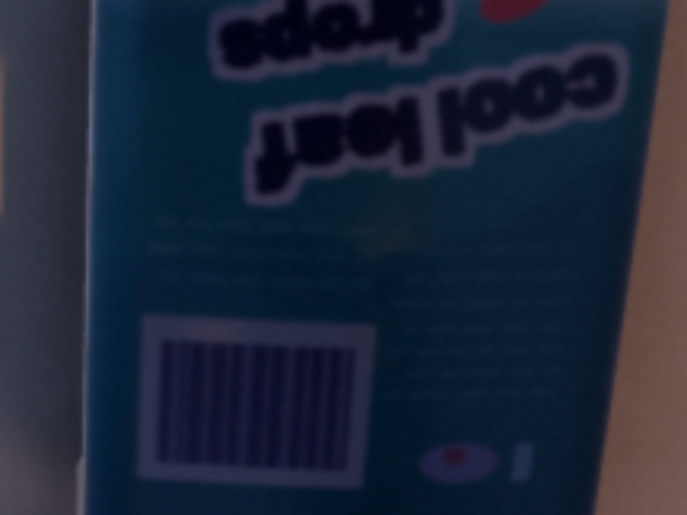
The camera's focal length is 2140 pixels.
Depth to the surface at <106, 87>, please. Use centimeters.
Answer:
21.5
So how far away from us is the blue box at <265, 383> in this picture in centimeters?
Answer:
22.7
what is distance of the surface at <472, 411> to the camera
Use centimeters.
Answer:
23.1
